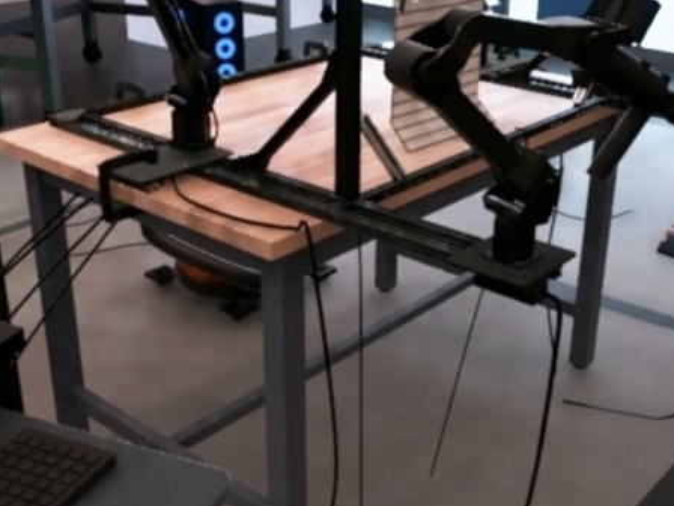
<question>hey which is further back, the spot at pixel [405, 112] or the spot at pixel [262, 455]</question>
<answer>The spot at pixel [262, 455]</answer>
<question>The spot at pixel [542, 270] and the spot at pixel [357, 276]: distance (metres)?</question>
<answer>Around 1.78 m</answer>
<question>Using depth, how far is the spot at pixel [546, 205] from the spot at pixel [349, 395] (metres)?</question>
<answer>Around 1.26 m</answer>
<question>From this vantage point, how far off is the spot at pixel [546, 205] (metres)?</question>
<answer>Around 1.28 m</answer>
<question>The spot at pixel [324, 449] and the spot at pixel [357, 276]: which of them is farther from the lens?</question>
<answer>The spot at pixel [357, 276]</answer>
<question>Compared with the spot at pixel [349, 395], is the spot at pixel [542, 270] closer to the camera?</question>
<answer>Yep</answer>
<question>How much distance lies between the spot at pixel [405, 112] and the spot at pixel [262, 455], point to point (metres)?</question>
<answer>Around 0.87 m</answer>
